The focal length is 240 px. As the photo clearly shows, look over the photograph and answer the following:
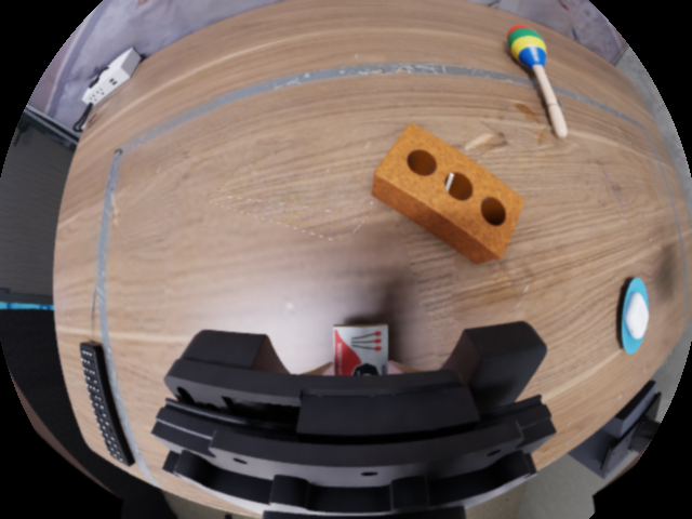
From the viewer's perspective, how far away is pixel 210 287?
18.1cm

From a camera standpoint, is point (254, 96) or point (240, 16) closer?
point (254, 96)

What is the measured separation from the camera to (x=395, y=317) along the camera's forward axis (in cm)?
17.2

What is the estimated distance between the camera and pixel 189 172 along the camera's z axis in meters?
0.20

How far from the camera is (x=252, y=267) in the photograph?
0.18m

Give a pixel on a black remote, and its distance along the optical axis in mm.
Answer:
(88, 348), 162 mm

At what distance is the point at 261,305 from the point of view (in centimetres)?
17.8

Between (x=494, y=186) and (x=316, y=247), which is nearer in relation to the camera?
(x=494, y=186)

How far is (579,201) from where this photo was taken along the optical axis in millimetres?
176

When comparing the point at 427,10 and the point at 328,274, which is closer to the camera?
the point at 328,274

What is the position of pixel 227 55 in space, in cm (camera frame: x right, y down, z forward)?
(-16.1, -27.7, 22.3)

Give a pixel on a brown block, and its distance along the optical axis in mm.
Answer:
(412,188), 143 mm

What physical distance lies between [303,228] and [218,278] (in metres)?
0.08

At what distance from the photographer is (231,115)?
20.4 centimetres

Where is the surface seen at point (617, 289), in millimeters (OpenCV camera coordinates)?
(326, 36, 160)

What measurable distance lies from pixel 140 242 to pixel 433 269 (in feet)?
0.92

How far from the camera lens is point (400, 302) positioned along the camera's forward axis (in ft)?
0.57

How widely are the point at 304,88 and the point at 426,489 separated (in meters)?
0.28

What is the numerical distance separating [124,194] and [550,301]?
1.535 feet
